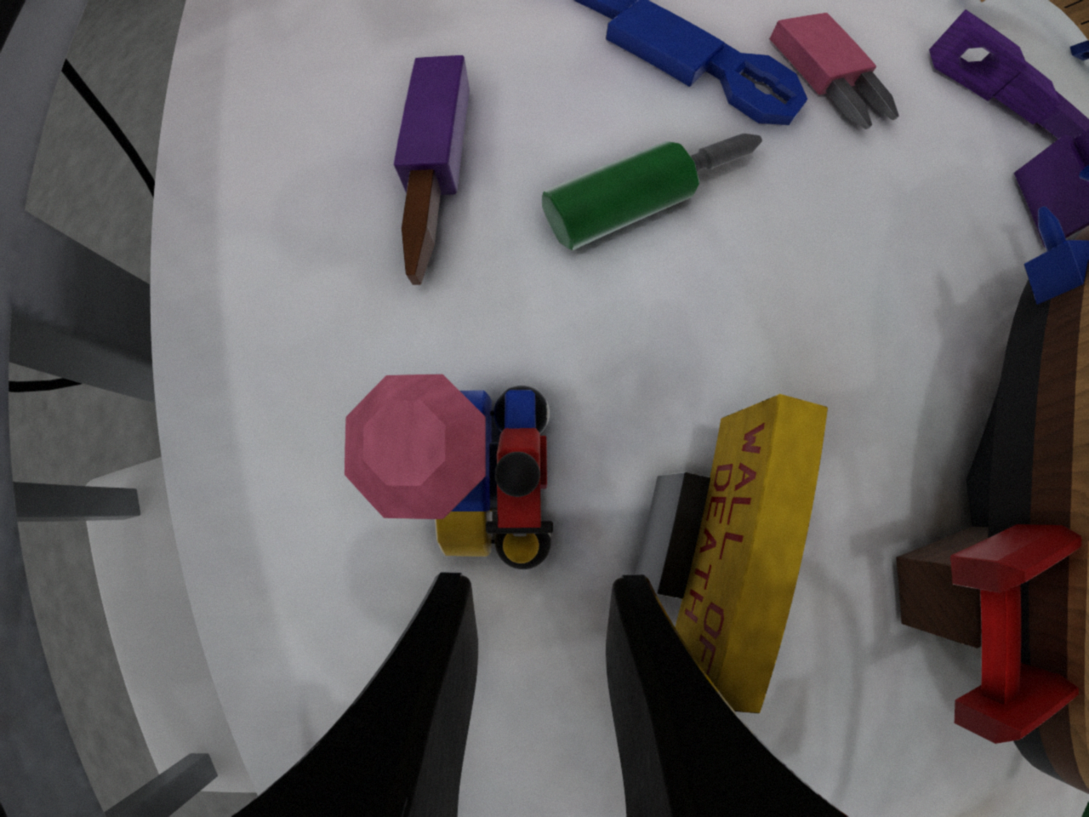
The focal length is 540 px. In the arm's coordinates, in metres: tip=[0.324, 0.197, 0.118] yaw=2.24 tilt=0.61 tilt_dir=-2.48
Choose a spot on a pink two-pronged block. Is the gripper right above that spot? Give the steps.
Pink two-pronged block: at (825, 53)
Going straight down, the gripper lands at: (541, 579)
Error right in the picture: about 0.105 m
Error up in the picture: about 0.176 m
Picture right, in the arm's axes = (cos(yaw), sin(yaw)) = (cos(2.24), sin(2.24)) = (-0.620, 0.784)
Picture up, in the arm's axes = (-sin(yaw), cos(yaw)) = (-0.784, -0.620)
Move = error right * picture right + error up * picture up = 0.105 * (-0.620, 0.784) + 0.176 * (-0.784, -0.620) = (-0.203, -0.027) m
Goal = tip + move = (0.324, 0.197) + (-0.203, -0.027) = (0.121, 0.170) m
Distance to move = sqrt((-0.203)^2 + (-0.027)^2) = 0.205 m
Lined up (within 0.02 m)? 0.205 >= 0.02, so no
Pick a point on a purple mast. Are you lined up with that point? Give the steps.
Purple mast: at (1009, 88)
Going straight down, the gripper lands at: (541, 579)
Error right in the picture: about 0.214 m
Error up in the picture: about 0.192 m
Picture right, in the arm's axes = (cos(yaw), sin(yaw)) = (cos(2.24), sin(2.24)) = (-0.620, 0.784)
Picture up, in the arm's axes = (-sin(yaw), cos(yaw)) = (-0.784, -0.620)
Move = error right * picture right + error up * picture up = 0.214 * (-0.620, 0.784) + 0.192 * (-0.784, -0.620) = (-0.283, 0.049) m
Goal = tip + move = (0.324, 0.197) + (-0.283, 0.049) = (0.041, 0.246) m
Distance to move = sqrt((-0.283)^2 + 0.049^2) = 0.287 m
Lined up (within 0.02 m)? 0.287 >= 0.02, so no
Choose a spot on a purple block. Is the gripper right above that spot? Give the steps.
Purple block: at (432, 124)
Going straight down, the gripper lands at: (541, 579)
Error right in the picture: about -0.030 m
Error up in the picture: about 0.123 m
Picture right, in the arm's axes = (cos(yaw), sin(yaw)) = (cos(2.24), sin(2.24)) = (-0.620, 0.784)
Picture up, in the arm's axes = (-sin(yaw), cos(yaw)) = (-0.784, -0.620)
Move = error right * picture right + error up * picture up = -0.030 * (-0.620, 0.784) + 0.123 * (-0.784, -0.620) = (-0.078, -0.100) m
Goal = tip + move = (0.324, 0.197) + (-0.078, -0.100) = (0.246, 0.097) m
Distance to move = sqrt((-0.078)^2 + (-0.100)^2) = 0.127 m
Lined up (within 0.02 m)? 0.127 >= 0.02, so no
